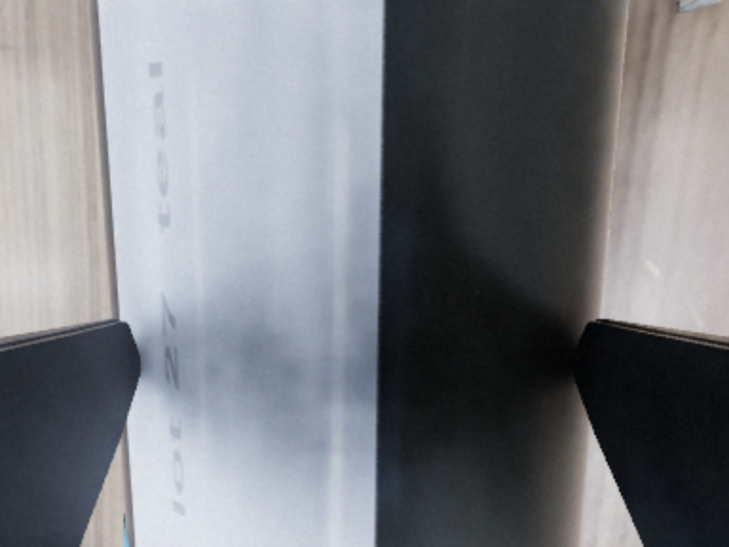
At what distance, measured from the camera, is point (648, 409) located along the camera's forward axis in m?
0.08

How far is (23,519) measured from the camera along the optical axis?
6.3 cm

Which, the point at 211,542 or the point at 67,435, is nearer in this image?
the point at 67,435

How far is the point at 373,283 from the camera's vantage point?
82 millimetres

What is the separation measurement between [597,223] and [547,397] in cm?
3.0

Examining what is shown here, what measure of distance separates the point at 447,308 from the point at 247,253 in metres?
0.03

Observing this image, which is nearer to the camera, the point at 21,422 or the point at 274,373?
the point at 21,422

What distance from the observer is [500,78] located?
0.263 ft

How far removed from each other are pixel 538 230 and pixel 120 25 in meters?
0.07

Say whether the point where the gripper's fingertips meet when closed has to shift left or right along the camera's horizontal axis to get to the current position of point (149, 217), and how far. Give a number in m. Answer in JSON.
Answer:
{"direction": "left", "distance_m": 0.032}

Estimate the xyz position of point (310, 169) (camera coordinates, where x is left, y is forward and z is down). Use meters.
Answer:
(0.007, 0.078, -0.014)

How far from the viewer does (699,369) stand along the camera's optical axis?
6.7 centimetres

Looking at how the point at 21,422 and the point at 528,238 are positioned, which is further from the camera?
the point at 528,238

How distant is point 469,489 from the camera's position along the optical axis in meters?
0.09

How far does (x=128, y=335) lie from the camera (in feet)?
0.30

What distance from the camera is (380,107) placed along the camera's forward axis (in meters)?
0.08

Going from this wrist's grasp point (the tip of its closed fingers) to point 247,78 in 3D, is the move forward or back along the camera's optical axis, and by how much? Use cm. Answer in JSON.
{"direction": "back", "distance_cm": 1.9}

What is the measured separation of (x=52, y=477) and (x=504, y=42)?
0.08 m

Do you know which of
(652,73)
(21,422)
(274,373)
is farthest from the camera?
(652,73)

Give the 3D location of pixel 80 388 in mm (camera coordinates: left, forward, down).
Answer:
(37, 75, 15)

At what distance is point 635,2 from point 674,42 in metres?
0.01

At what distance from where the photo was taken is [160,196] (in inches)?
3.43

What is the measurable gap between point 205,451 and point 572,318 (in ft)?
0.21

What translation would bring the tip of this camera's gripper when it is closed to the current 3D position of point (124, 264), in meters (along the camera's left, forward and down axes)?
(0.040, 0.001, -0.013)

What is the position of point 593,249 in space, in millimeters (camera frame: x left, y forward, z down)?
(-38, 100, -4)

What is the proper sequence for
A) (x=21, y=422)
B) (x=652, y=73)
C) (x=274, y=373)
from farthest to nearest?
(x=652, y=73), (x=274, y=373), (x=21, y=422)

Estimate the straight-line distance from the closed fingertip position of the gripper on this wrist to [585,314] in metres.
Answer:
0.04
